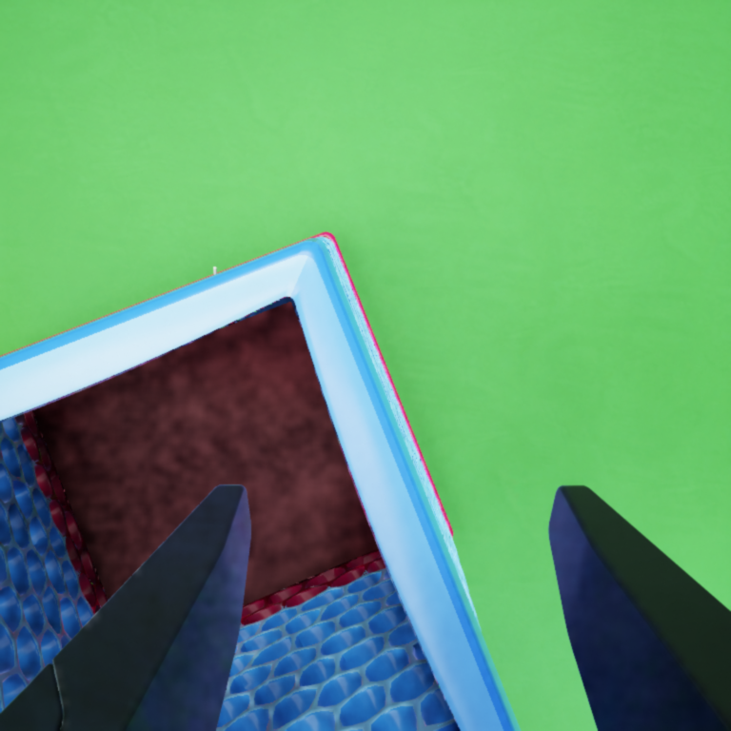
Q: I want to know how far the surface at (313, 232) is from the camera. (Unit: centimeters) Round it.
A: 24cm.
Q: The surface at (584, 361): nearer than 12cm to the end effector's fingertips?
A: No.
Q: What's the forward offset of the surface at (598, 83) from the fingertips along the tool axis in centimeters? Round it.
A: 20cm.
Q: On which side, left or right, of the fingers is the surface at (598, 83)?
A: Right.
